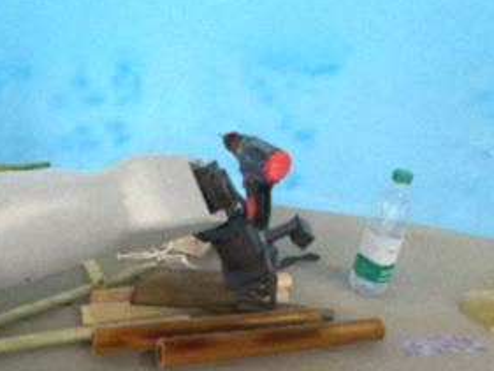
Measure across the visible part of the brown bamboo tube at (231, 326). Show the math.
Physical size: about 33.1 cm
Opposite edges: (91, 341), (321, 318)
Apparent size = sqrt((321 - 91)^2 + (341 - 318)^2) = 231 px
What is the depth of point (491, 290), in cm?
89.6
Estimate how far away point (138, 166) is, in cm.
52.7
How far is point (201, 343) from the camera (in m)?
0.62
